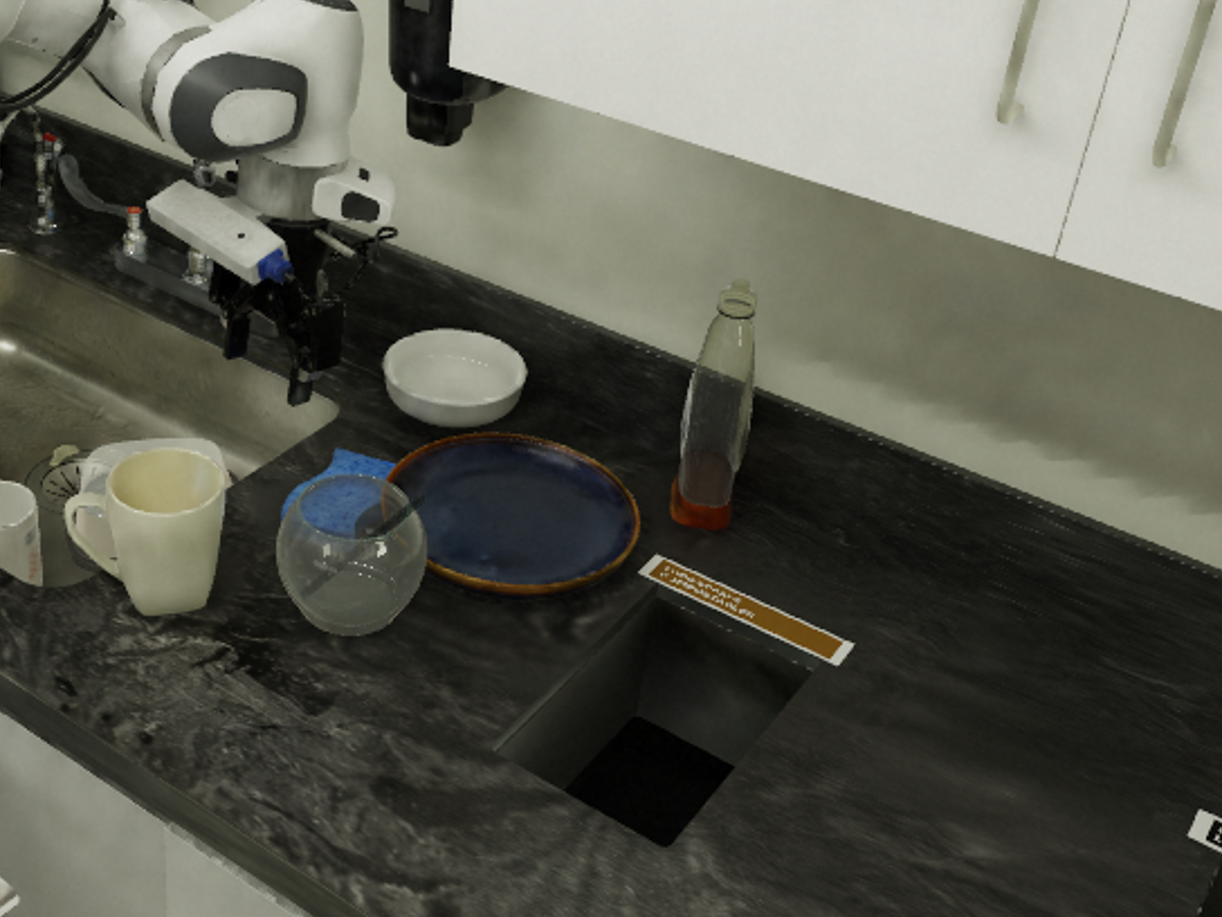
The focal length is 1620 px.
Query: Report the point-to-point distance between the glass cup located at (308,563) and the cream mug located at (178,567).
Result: 11 cm
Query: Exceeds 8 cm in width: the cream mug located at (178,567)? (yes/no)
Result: yes
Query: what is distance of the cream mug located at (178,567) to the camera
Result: 127 cm
